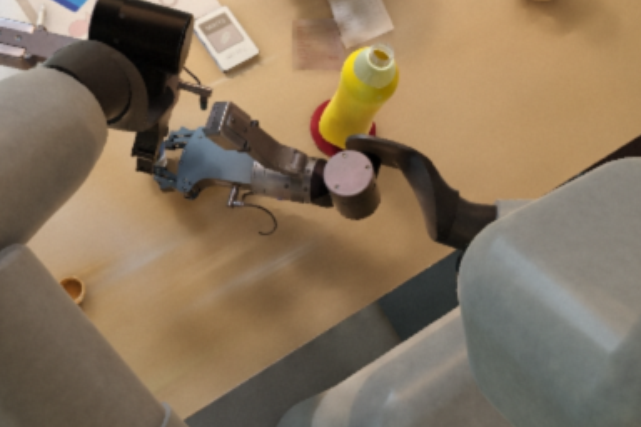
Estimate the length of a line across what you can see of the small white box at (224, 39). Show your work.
Physical size ≈ 5.9 cm
Edges: (208, 51), (241, 27)
Apparent size = sqrt((241 - 208)^2 + (51 - 27)^2) = 41 px
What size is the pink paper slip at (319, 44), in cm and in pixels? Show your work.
Physical size ≈ 7.1 cm
Edges: (292, 44), (341, 44)
Apparent size = 341 - 292 = 49 px
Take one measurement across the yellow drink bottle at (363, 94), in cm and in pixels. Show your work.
Physical size ≈ 5.7 cm
Edges: (339, 84), (384, 103)
Apparent size = sqrt((384 - 339)^2 + (103 - 84)^2) = 49 px
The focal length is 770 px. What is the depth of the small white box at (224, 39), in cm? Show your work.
Distance = focal length * physical size / apparent size = 770 * 5.9 / 41 = 110.8 cm
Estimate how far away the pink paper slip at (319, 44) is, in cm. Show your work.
Distance = focal length * physical size / apparent size = 770 * 7.1 / 49 = 111.6 cm
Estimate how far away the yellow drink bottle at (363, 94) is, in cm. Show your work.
Distance = focal length * physical size / apparent size = 770 * 5.7 / 49 = 89.6 cm
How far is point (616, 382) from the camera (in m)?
0.302
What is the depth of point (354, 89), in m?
0.892
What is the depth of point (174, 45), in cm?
66.0
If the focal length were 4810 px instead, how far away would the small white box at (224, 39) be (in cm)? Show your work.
Distance = focal length * physical size / apparent size = 4810 * 5.9 / 41 = 692.2 cm
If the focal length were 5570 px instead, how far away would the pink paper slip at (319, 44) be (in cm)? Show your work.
Distance = focal length * physical size / apparent size = 5570 * 7.1 / 49 = 807.1 cm
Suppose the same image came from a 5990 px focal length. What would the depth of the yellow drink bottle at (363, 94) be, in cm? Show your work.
Distance = focal length * physical size / apparent size = 5990 * 5.7 / 49 = 696.8 cm
